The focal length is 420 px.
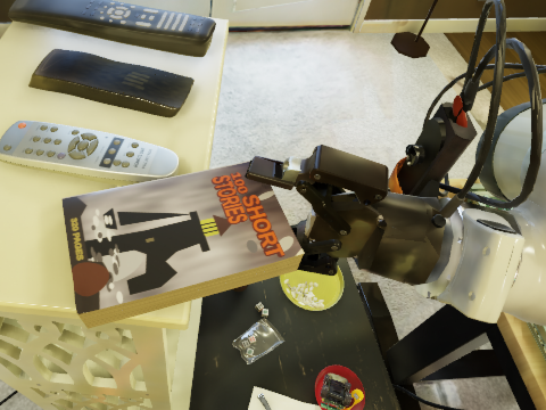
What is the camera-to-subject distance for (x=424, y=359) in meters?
1.175

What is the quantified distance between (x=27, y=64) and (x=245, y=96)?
1790mm

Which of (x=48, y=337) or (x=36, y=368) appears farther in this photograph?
(x=36, y=368)

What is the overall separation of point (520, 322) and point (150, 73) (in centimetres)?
83.8

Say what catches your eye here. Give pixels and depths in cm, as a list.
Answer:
- book (132, 277): 29.7 cm
- yellow round tray (330, 295): 117.4 cm
- silver remote (135, 167): 35.9 cm
- black remote (187, 42): 47.4 cm
- dark rectangular block (150, 97): 42.2 cm

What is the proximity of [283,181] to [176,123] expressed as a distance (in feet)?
0.538

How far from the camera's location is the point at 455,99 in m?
0.352

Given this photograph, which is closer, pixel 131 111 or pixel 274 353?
pixel 131 111

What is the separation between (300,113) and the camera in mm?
2183

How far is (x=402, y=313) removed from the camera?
1.642m

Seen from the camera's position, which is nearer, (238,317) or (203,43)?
(203,43)

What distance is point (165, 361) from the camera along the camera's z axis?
1.480ft

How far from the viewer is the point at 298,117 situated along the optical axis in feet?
7.087

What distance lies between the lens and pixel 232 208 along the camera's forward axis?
0.349 meters

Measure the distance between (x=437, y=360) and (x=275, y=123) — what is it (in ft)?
4.380

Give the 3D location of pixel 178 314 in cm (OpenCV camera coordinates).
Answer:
(-7.3, 8.4, 31.6)

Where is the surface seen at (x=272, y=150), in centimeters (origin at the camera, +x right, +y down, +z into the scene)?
(-0.5, -25.6, 199.6)

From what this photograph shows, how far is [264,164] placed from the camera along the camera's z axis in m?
0.335
